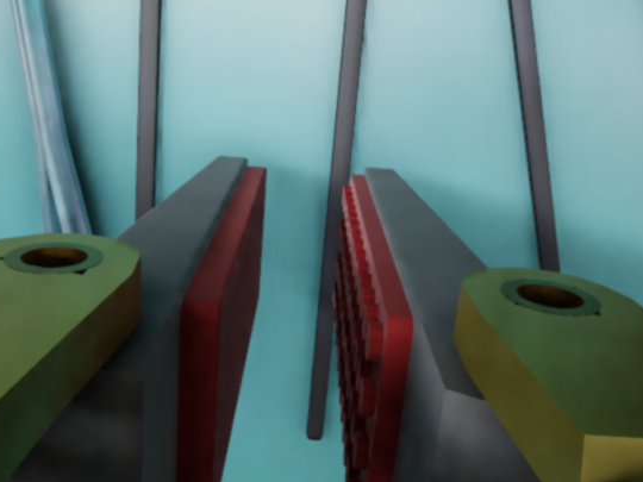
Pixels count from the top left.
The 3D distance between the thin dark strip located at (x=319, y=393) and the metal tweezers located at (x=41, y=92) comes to 0.075 meters.
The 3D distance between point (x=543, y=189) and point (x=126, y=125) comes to 0.075 meters.
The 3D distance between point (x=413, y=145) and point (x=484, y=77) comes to 0.016 meters.
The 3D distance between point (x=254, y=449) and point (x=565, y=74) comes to 0.094 meters.
